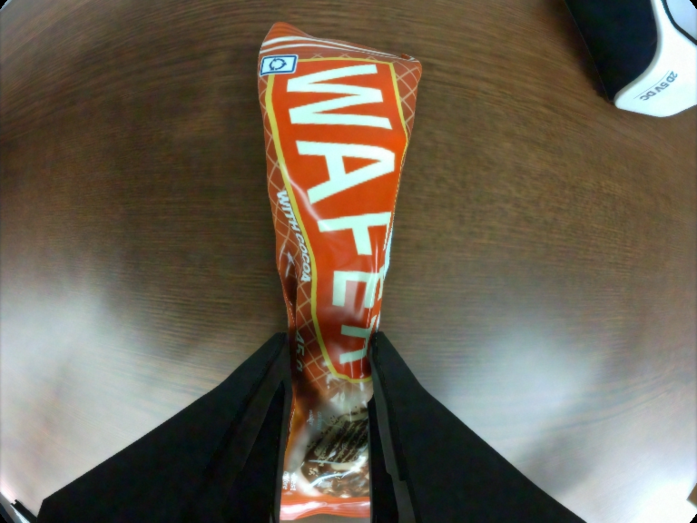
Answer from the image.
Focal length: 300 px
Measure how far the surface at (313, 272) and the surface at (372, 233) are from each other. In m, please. 0.020
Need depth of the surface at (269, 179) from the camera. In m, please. 0.070
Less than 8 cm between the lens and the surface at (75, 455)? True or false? false
